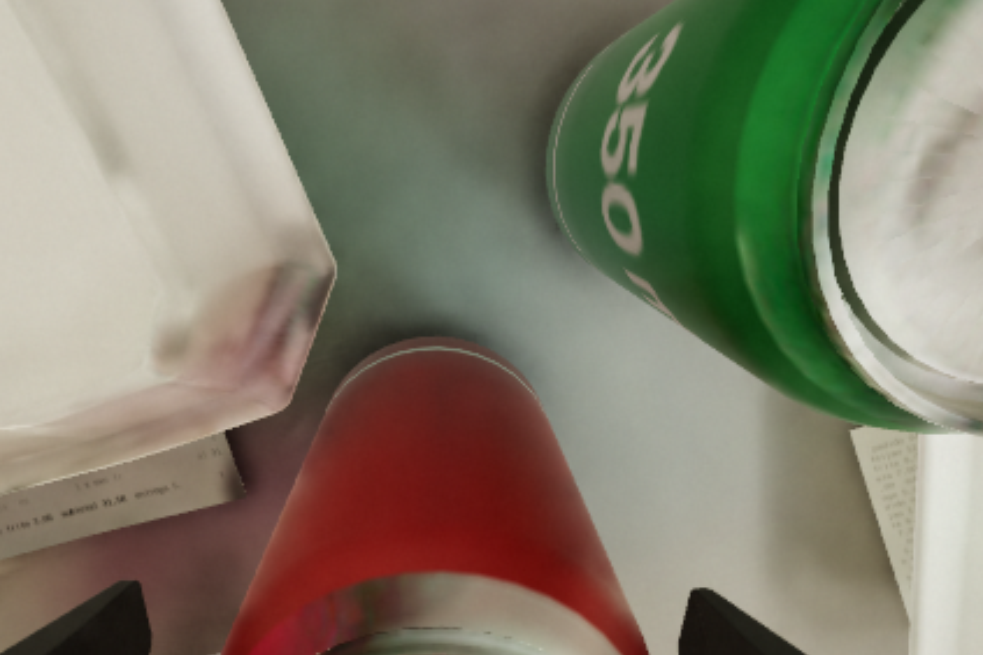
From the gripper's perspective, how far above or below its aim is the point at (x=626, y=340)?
up: 9 mm
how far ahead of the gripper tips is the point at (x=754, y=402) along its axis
approx. 93 mm
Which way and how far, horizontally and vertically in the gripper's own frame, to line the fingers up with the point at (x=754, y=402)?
right: 99 mm, then down: 10 mm
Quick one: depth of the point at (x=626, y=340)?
approx. 190 mm
